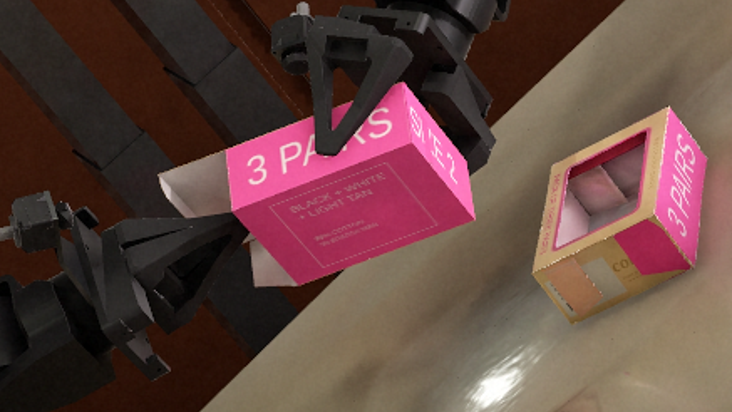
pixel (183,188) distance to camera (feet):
7.5
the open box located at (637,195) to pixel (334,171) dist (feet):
0.7
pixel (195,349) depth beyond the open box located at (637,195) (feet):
4.4
